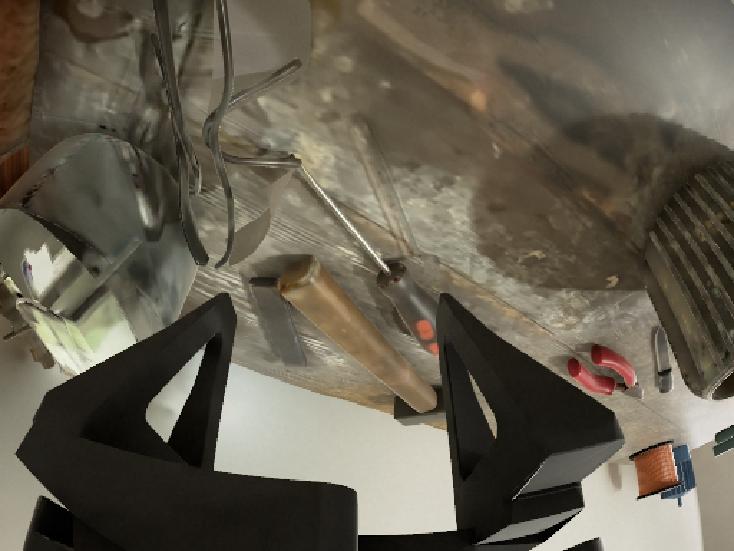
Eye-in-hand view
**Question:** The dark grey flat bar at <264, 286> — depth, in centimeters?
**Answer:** 26.4 centimeters

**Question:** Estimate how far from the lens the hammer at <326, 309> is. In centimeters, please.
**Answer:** 25.2 centimeters

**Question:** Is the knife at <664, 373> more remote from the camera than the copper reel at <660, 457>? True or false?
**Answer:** False

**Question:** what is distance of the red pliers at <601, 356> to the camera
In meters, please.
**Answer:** 0.304 meters

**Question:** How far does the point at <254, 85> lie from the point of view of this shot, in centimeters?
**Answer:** 12.7 centimeters

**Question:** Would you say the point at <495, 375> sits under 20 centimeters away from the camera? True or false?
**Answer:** True

